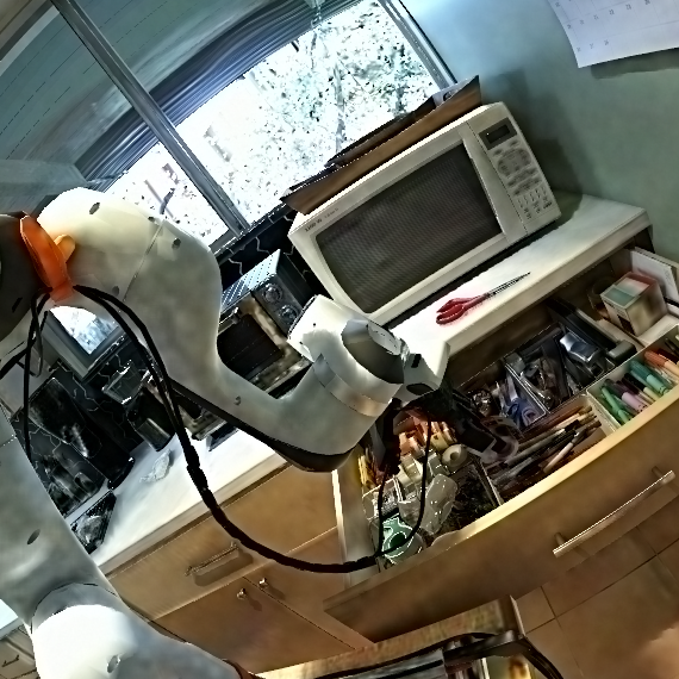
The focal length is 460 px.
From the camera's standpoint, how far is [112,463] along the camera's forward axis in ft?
4.788

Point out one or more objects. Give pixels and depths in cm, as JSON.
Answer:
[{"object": "red scissors", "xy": [458, 311], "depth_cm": 87.3}, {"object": "brown tray", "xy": [468, 98], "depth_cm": 85.8}, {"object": "open wooden drawer", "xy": [667, 433], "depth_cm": 47.2}, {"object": "white microwave", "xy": [499, 195], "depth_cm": 85.4}]

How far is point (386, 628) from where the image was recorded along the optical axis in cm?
57.3

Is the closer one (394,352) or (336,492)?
(394,352)

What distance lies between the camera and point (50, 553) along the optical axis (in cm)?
33.0

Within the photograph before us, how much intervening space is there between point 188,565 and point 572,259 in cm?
111.6

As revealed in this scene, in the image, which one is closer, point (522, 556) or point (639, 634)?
point (522, 556)

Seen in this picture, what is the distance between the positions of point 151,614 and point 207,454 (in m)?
0.547

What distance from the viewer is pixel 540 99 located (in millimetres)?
862

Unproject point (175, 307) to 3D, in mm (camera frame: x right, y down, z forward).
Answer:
(-140, -29, 374)

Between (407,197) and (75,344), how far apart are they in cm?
130.3

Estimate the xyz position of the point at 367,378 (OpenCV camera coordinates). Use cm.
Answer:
(2.8, 3.9, 46.0)

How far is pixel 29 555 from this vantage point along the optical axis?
11.43 inches

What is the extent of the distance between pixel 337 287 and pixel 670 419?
667 millimetres

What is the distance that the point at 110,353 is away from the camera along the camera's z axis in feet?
4.771

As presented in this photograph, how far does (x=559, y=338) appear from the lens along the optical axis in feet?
2.872

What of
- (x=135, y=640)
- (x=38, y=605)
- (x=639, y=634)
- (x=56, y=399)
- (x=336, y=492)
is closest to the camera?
(x=135, y=640)

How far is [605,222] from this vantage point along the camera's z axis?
31.38 inches
